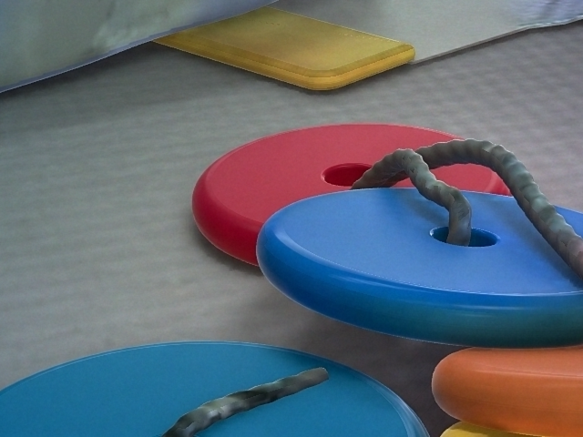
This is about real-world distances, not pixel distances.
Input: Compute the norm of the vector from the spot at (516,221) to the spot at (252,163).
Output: 10.9 centimeters
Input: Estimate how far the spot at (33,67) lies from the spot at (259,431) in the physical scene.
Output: 28.7 centimeters
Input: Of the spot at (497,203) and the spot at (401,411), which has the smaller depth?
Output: the spot at (401,411)
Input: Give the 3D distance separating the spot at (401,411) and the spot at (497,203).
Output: 9.9 centimeters
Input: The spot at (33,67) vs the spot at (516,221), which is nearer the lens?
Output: the spot at (516,221)
